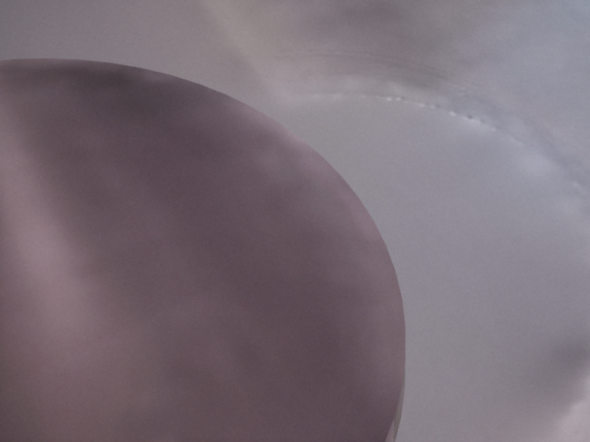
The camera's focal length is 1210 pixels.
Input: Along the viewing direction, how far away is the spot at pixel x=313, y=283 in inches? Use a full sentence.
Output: By my estimate, the spot at pixel x=313, y=283 is 23.8in from the camera.
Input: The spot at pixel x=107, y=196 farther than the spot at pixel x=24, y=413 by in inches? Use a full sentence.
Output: The range offset of the spot at pixel x=107, y=196 beyond the spot at pixel x=24, y=413 is 3.6in.
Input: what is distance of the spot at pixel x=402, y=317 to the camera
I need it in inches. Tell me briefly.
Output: The depth of the spot at pixel x=402, y=317 is 23.8in.
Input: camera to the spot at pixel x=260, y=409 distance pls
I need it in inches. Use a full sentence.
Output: The distance between the lens and the spot at pixel x=260, y=409 is 21.7in.
